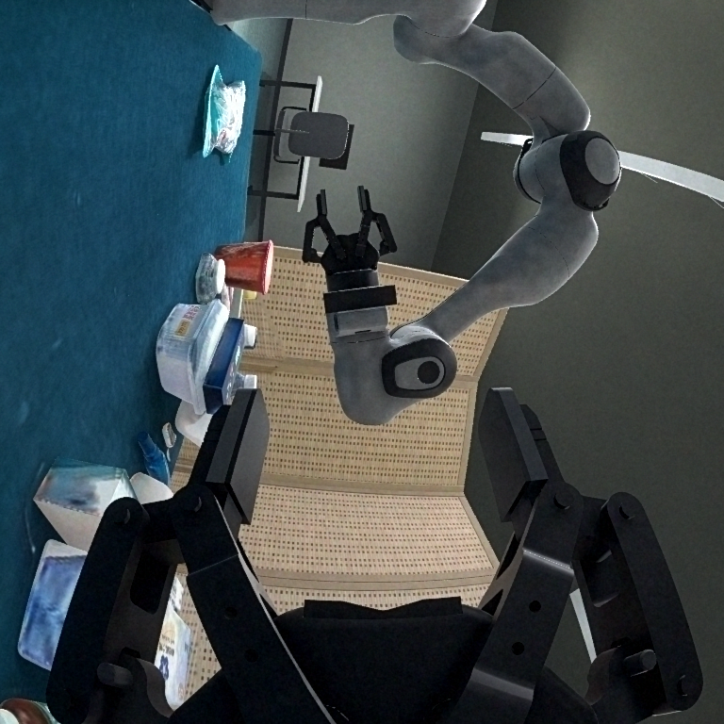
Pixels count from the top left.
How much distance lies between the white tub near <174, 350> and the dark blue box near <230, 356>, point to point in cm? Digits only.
9.2
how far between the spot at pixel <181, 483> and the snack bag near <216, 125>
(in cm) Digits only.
127.7
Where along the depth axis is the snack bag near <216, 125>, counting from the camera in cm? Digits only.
47.9
